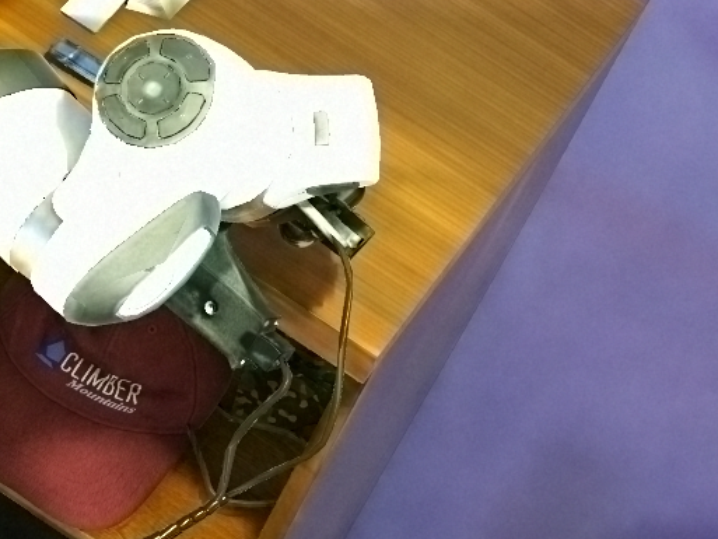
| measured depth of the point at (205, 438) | 296 cm |
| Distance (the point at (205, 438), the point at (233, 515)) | 7 cm |
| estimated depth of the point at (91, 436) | 289 cm |
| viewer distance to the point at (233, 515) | 292 cm |
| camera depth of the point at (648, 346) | 306 cm |
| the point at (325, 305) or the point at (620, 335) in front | The point at (325, 305) |
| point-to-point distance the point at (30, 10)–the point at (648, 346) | 65 cm |
